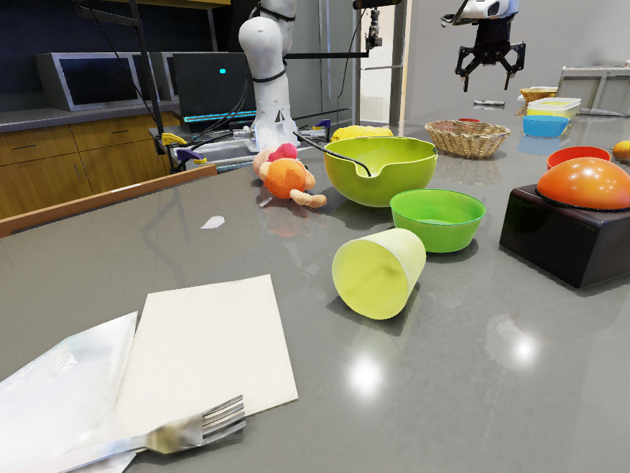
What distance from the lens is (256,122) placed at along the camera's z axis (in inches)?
44.13

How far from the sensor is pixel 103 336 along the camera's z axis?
31.6cm

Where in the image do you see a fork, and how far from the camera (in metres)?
[175, 443], 0.223 metres

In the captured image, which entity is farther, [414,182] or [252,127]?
[252,127]

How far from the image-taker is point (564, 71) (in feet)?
4.091

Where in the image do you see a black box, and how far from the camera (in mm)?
(578, 201), 335 mm

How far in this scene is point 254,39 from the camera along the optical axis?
3.027 feet

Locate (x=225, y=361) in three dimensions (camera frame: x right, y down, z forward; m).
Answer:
(-0.074, 0.103, 0.287)

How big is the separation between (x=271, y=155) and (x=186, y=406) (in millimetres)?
448

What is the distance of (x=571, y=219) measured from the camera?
13.26 inches

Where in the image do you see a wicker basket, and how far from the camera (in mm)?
(483, 142), 766 mm

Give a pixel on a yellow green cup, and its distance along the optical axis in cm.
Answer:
(378,281), 37.2 cm

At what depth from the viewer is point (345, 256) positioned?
1.129ft

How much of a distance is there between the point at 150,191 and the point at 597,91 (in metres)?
1.567

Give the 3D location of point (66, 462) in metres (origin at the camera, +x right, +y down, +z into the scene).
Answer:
(-0.147, 0.133, 0.210)

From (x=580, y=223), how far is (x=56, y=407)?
18.61 inches

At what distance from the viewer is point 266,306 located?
1.136 ft

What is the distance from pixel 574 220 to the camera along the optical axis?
334mm

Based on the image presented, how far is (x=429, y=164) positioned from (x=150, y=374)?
1.392 ft

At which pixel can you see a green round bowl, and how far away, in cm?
(452,223), 48.4 cm

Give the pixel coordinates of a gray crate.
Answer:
[598,88]

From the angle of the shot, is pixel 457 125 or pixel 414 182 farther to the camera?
pixel 457 125

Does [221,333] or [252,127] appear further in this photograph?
[252,127]
